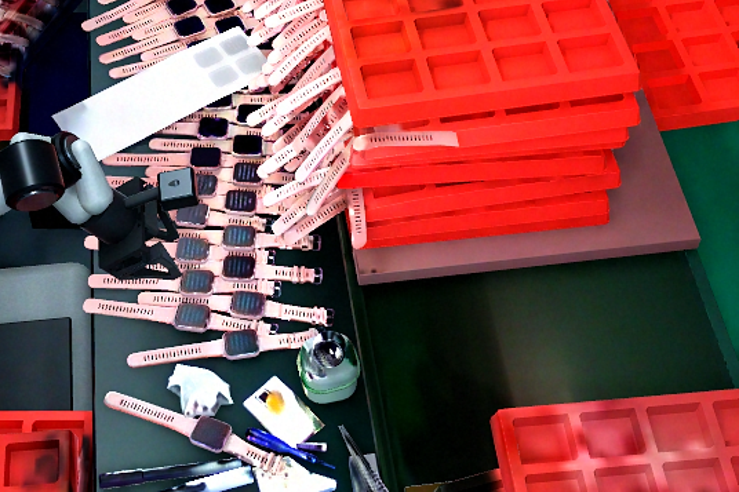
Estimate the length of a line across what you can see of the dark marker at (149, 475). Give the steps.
Real size: about 16.4 cm
Edges: (99, 481), (240, 465)
Apparent size = sqrt((240 - 99)^2 + (481 - 465)^2) = 142 px
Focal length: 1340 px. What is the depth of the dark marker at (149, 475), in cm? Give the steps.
Distance from the camera = focal length * real size / apparent size = 1340 * 16.4 / 142 = 154.8 cm
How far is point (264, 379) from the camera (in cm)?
164.3
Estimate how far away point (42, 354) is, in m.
2.314
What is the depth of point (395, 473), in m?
1.543
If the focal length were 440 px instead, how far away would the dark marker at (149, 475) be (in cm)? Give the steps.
Distance from the camera = focal length * real size / apparent size = 440 * 16.4 / 142 = 50.8 cm
